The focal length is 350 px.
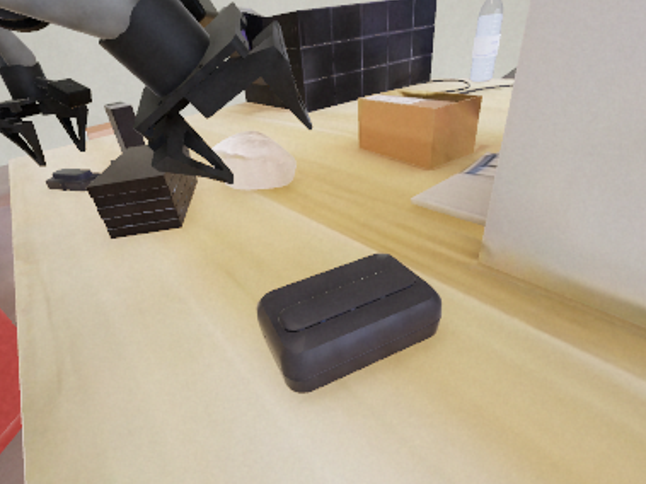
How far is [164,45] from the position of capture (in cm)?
21.1

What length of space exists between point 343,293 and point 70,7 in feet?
0.739

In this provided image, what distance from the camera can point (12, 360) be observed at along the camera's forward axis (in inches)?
36.00

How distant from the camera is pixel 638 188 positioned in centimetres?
21.7

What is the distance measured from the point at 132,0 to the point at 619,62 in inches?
10.60

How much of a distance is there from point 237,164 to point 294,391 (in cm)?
34.7

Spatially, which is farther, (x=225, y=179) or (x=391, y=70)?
(x=391, y=70)

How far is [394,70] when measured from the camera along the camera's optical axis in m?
1.050

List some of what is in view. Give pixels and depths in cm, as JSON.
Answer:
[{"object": "larger black case", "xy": [374, 302], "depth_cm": 22.4}, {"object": "small open cardboard box", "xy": [404, 116], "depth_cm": 51.6}, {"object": "clear water bottle", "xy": [493, 12], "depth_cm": 94.8}, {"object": "small black container", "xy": [62, 179], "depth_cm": 57.4}]

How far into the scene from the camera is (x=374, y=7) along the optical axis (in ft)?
3.046

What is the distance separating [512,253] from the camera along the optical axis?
0.946 feet

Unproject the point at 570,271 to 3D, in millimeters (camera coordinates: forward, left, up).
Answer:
(262, -171, -22)

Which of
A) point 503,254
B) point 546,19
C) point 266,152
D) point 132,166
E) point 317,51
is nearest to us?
point 546,19

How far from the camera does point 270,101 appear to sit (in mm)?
1055

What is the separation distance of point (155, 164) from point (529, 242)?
293mm

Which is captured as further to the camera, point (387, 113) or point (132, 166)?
point (387, 113)

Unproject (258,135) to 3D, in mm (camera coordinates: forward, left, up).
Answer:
(507, 103, 156)

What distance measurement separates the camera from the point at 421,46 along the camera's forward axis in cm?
108.0
